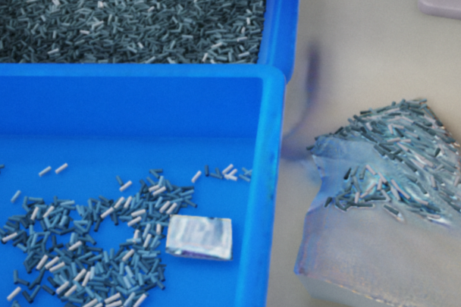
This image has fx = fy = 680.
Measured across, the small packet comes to 38 millimetres.
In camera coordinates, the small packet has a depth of 392 millimetres.
